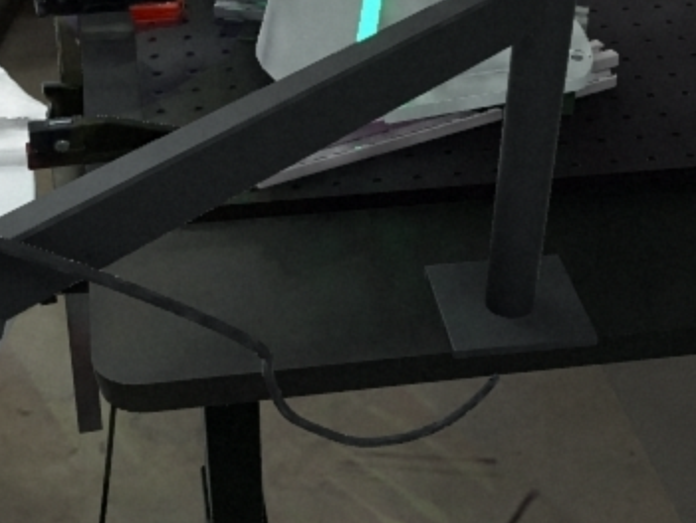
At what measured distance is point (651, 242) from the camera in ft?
2.624

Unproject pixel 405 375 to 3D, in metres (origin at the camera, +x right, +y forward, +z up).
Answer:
(0.031, 0.719, -0.062)

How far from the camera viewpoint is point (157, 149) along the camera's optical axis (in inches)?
18.97

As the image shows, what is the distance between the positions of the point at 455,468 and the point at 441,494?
0.170ft

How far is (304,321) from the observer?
2.408ft

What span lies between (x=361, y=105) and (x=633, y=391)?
1.464 metres

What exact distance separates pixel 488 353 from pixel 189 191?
270 millimetres

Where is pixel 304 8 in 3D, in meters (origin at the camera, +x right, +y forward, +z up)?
(-0.027, 0.839, 0.157)

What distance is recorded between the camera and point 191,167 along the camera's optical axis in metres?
0.485

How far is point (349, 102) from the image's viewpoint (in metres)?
0.539

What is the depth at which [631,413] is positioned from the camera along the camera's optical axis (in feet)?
6.210

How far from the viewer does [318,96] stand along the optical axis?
0.522 meters

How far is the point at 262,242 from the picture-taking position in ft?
2.600

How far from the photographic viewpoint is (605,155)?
0.852 metres

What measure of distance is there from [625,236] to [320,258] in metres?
0.185

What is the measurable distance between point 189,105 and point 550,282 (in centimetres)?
28.3

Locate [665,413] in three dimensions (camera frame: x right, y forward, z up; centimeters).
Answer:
(45.1, 189.4, -21.6)
